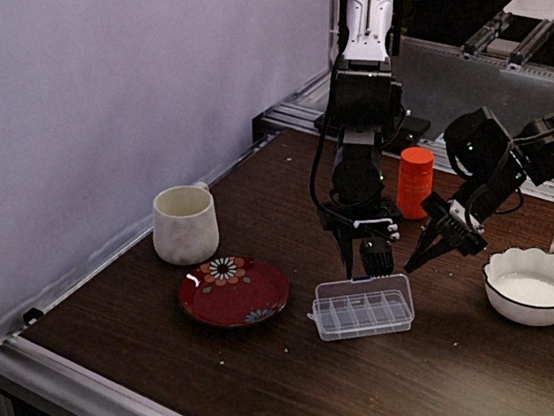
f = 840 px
the red floral dish at (207, 301) camera distance	1186 mm
the surface at (0, 19) vs the white cup at (179, 242) farther	the white cup at (179, 242)
depth of the white scalloped bowl at (527, 283)	1211 mm
proximity winner the surface at (406, 402) vs the surface at (78, 278)	the surface at (406, 402)
the clear plastic pill organizer at (358, 307) distance from lens	1118 mm
Distance (the red floral dish at (207, 301), the white cup at (179, 242))	109 mm
